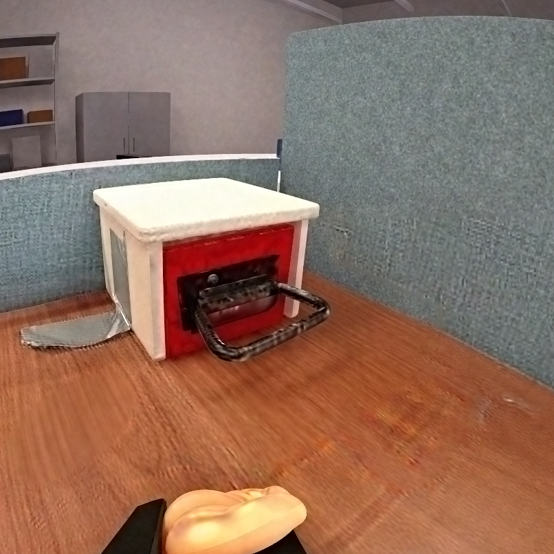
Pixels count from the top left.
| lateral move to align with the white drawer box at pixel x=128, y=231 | 59 mm to the left |
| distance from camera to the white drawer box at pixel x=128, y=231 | 231 mm |
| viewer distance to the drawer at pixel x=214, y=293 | 260 mm |
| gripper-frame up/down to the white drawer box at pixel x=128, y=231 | 104 mm up |
